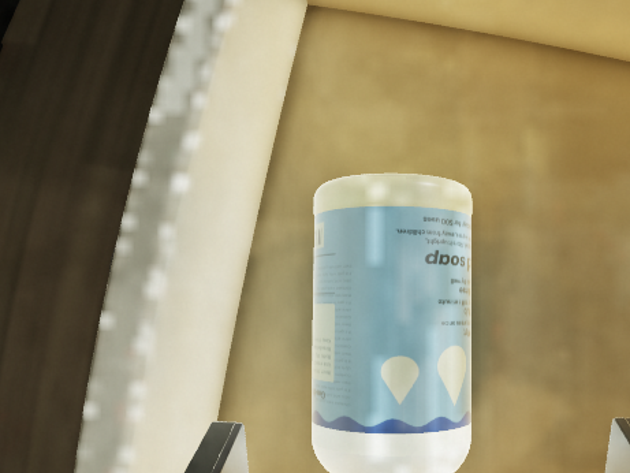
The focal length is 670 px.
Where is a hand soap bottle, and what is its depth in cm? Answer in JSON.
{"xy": [410, 267], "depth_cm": 25.1}
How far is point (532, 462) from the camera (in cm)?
29.3
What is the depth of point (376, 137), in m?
0.331
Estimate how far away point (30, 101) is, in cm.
111.4
